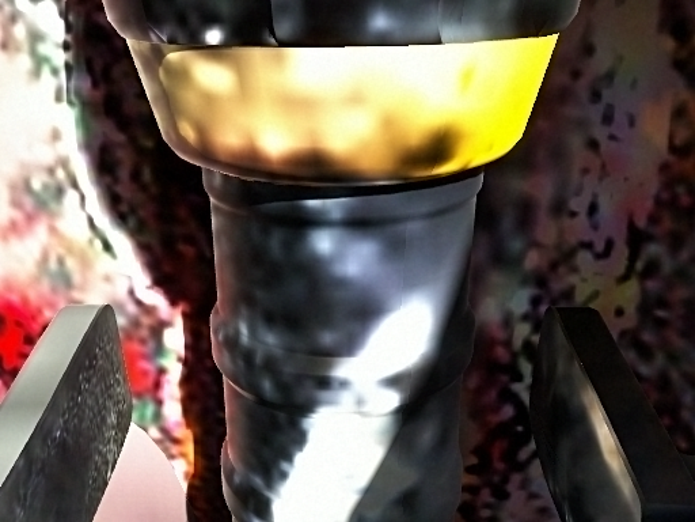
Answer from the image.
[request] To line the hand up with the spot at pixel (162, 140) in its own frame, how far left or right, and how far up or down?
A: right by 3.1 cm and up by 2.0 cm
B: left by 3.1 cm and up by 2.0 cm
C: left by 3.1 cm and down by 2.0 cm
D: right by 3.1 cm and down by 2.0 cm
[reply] B
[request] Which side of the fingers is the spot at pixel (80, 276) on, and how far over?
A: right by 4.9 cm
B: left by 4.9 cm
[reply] B
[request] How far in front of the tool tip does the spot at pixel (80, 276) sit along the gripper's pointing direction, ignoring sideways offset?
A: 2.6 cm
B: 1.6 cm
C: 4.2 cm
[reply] A
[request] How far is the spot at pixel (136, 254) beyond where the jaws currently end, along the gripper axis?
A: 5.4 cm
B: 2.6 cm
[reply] B
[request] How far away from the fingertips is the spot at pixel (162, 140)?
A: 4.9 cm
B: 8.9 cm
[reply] A
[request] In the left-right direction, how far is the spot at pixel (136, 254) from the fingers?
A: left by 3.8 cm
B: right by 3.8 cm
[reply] A
